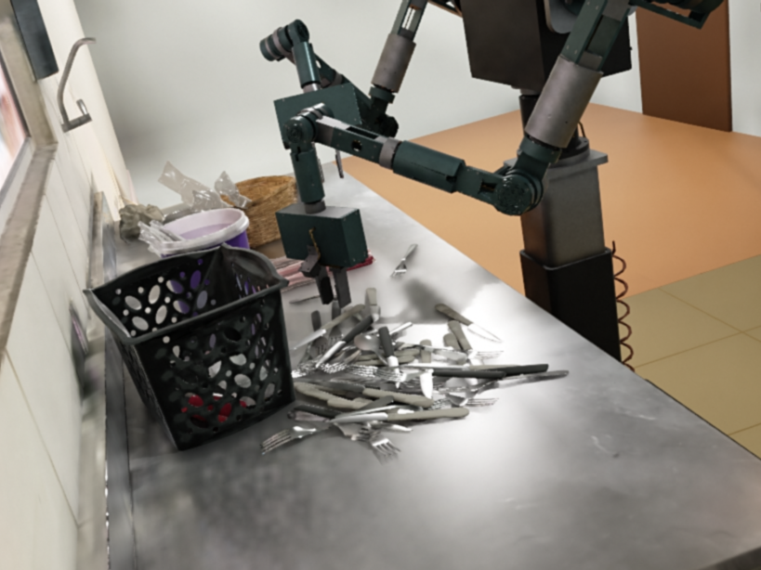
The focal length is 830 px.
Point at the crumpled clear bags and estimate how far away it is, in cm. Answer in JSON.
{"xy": [201, 197], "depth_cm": 182.2}
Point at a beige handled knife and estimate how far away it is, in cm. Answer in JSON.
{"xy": [369, 392], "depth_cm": 114.6}
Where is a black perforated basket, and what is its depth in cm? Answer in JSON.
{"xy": [162, 373], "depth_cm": 108.4}
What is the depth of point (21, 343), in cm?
85.5
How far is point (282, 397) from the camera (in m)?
1.186
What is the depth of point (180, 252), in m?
1.484
